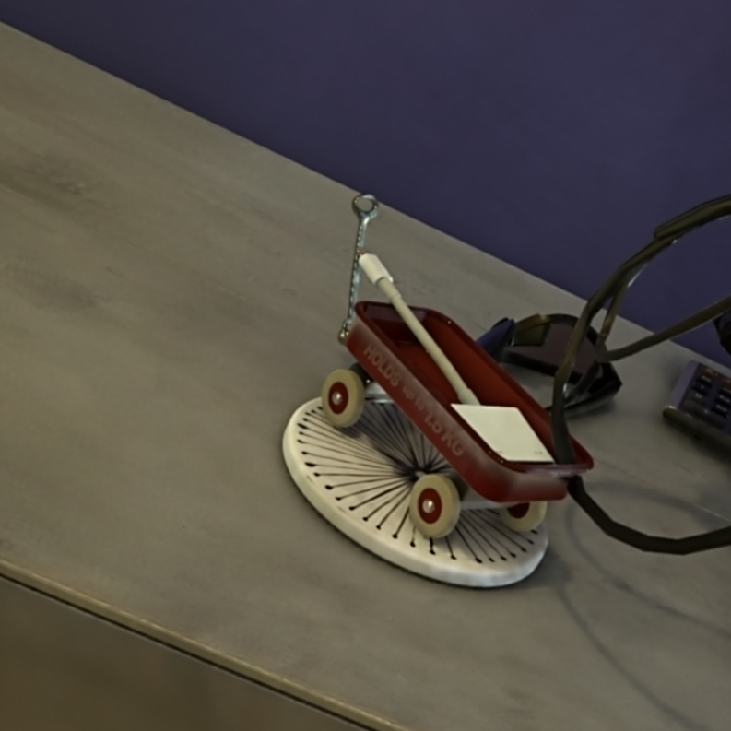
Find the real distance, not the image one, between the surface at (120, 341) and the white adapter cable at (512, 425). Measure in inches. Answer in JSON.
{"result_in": 5.8}
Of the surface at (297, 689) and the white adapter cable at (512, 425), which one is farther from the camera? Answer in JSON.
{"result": "white adapter cable at (512, 425)"}
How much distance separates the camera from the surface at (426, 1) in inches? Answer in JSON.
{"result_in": 26.7}
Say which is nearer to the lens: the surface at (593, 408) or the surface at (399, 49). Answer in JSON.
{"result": "surface at (593, 408)"}
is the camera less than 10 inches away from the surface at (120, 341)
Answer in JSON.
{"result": false}
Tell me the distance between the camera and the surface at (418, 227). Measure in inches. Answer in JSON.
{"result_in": 27.9}
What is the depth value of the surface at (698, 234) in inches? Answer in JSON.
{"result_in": 28.4}
